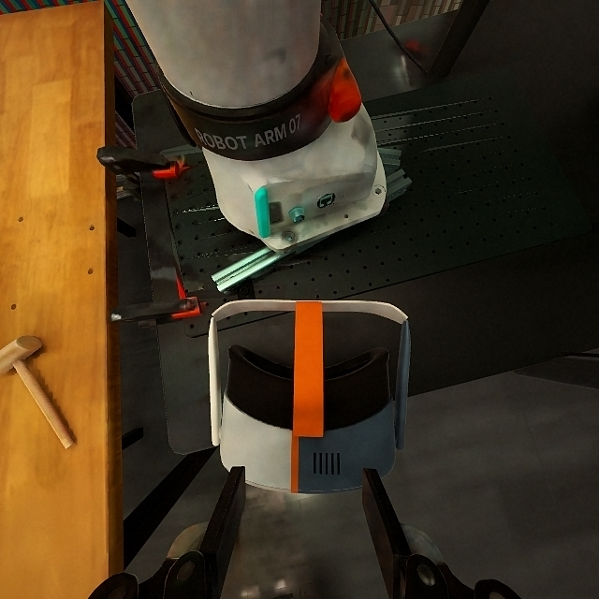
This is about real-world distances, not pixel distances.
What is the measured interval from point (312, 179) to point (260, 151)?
0.182 feet

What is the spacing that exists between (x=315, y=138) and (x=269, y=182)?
5.1 cm

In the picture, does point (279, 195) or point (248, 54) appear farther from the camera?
point (279, 195)

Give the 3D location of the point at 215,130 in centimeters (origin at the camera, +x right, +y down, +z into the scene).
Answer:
(-5.8, -11.6, 14.2)

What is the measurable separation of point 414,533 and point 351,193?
0.876ft

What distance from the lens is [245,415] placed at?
0.187 m

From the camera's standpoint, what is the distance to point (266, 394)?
18.8 cm

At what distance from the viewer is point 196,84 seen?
12.2 cm

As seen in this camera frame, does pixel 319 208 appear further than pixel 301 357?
Yes

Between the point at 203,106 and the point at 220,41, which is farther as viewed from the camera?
the point at 203,106

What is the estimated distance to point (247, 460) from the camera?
0.179m

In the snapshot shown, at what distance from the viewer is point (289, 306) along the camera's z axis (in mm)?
215

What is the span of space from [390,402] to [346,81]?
26.0 centimetres

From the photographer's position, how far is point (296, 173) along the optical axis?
18.5cm

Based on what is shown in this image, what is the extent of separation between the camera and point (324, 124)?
0.164 m

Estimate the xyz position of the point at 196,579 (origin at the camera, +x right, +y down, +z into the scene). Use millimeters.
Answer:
(-33, 89, 66)

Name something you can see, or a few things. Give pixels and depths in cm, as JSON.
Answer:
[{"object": "wooden mallet", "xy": [21, 347], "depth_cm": 30.1}]

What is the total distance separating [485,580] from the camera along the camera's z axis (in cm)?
6.6
